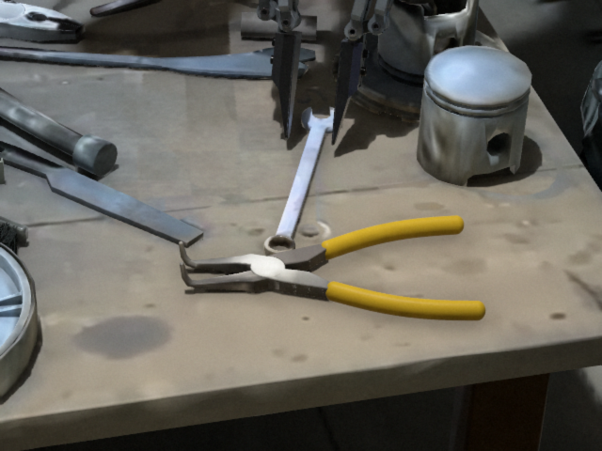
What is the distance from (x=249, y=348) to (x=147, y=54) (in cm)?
28.4

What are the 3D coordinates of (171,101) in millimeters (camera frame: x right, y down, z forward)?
(-76, -72, 1124)

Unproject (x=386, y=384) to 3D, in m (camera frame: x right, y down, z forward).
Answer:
(0.042, 0.079, 0.946)

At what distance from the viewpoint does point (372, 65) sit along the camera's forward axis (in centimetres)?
114.9

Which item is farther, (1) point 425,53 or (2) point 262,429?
(2) point 262,429

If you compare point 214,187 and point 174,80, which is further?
point 174,80

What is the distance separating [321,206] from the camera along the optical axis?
41.14 inches

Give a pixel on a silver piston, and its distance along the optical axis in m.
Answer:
[458, 86], 1.039 m

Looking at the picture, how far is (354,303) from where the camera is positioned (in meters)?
0.969

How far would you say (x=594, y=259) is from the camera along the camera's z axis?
101.5 centimetres

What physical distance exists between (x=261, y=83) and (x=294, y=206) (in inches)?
5.28

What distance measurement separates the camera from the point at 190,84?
1.141 metres

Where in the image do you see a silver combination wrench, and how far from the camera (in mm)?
(290, 209), 1032 mm

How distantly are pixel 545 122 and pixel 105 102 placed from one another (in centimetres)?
25.7

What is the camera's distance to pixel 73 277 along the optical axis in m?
0.986

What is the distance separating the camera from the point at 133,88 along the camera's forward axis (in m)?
1.134

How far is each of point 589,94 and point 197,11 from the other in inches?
11.03

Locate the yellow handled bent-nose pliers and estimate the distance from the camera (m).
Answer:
(294, 261), 0.989 m

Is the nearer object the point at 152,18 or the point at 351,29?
the point at 351,29

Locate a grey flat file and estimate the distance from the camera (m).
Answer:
(152, 217), 1.024 m

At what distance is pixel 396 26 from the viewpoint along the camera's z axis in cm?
111.8
